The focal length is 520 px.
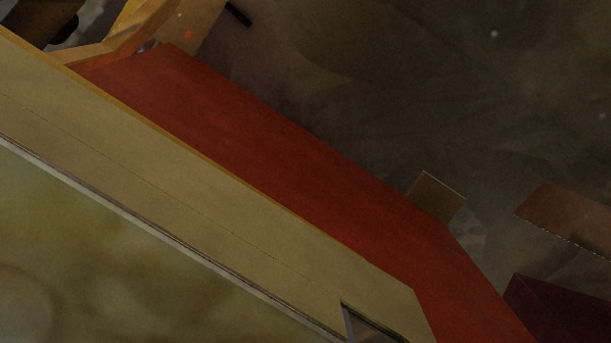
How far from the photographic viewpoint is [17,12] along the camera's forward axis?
1.710 feet

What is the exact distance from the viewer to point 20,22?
551 millimetres

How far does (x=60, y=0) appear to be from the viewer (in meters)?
0.602

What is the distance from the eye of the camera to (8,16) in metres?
0.510

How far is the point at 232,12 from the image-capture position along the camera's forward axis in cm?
87.8
